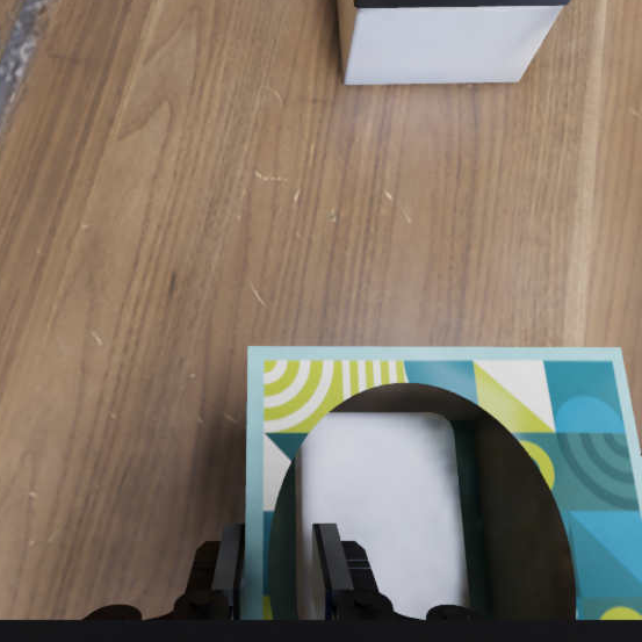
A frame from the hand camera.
| tool-frame move to the black-lidded white box at (382, 50) | 6.1 centimetres to the right, 20.1 centimetres up, 19.7 centimetres forward |
